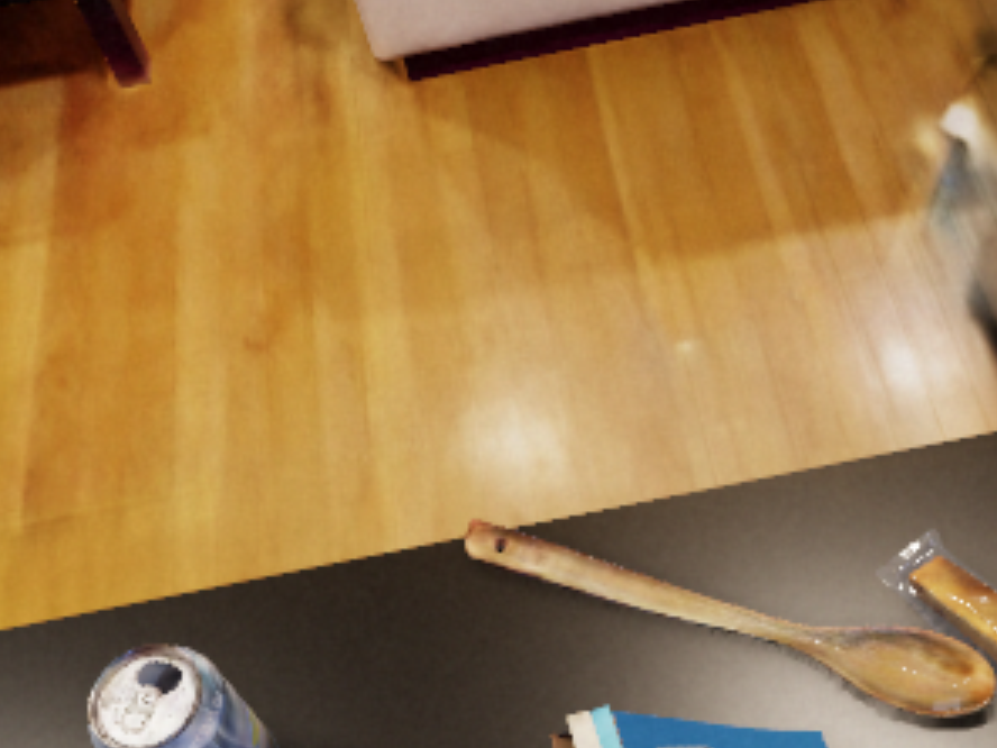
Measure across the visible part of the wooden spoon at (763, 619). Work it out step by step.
Physical span: about 30.8 cm
Opposite edges: (472, 522), (992, 696)
Span in pixels = sqrt((992 - 472)^2 + (696 - 522)^2) = 548 px
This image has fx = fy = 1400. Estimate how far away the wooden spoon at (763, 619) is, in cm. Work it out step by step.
Distance = focal length * physical span / span in pixels = 1400 * 30.8 / 548 = 78.7 cm
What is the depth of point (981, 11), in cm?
212.2
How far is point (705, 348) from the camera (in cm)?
182.4
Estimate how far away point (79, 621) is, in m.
0.825
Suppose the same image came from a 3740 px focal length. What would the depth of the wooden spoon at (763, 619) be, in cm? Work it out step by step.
Distance = focal length * physical span / span in pixels = 3740 * 30.8 / 548 = 210.2 cm
